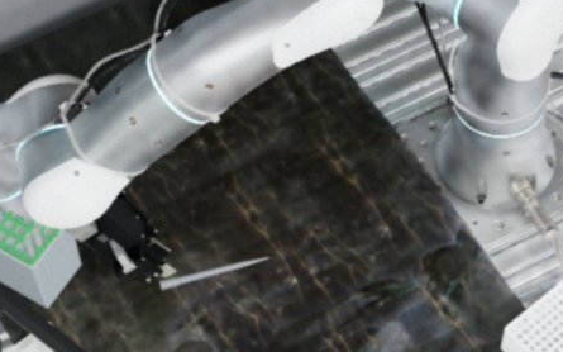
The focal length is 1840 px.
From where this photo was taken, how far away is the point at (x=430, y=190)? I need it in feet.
About 8.3 ft
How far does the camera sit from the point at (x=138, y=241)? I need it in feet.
About 7.7 ft
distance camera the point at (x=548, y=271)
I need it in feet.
About 8.1 ft
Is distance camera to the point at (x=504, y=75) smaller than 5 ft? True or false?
False
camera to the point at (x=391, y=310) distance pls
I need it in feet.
About 8.0 ft
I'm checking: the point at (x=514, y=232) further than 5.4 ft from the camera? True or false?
True
